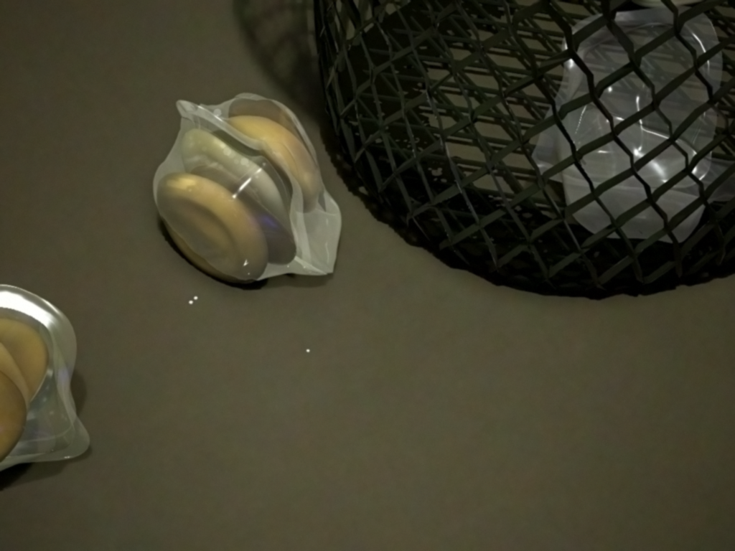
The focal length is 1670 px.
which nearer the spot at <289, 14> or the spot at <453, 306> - the spot at <453, 306>
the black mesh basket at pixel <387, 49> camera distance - 40.1 centimeters
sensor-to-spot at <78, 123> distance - 38.4 centimeters
